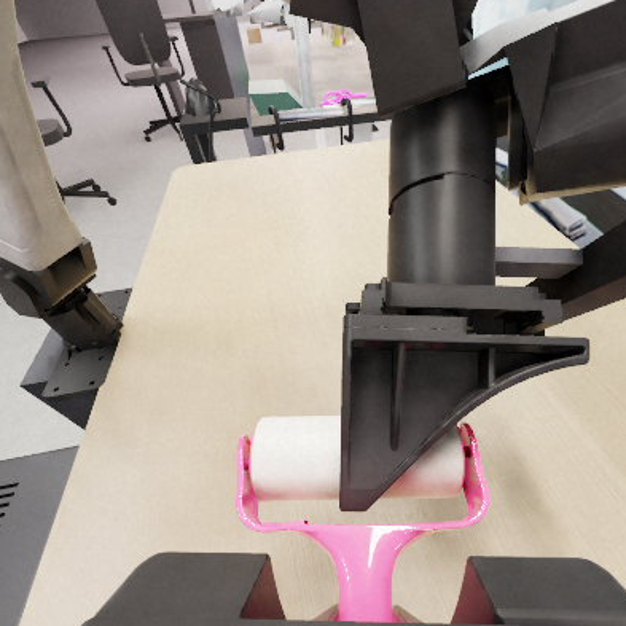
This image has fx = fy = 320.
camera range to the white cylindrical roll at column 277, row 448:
14.1cm
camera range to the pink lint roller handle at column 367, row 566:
10.0cm
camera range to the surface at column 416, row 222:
16.2cm
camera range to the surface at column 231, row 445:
30.9cm
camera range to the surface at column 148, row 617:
3.3cm
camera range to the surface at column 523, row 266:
16.7cm
